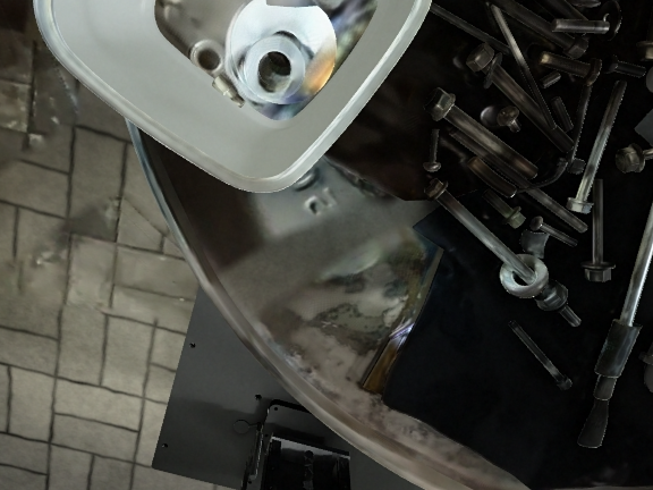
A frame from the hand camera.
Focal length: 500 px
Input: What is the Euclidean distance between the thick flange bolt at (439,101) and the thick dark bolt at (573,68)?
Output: 5.9 cm
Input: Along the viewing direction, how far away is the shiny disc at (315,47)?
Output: 20.8 cm
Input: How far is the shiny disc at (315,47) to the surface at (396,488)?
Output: 93.7 cm
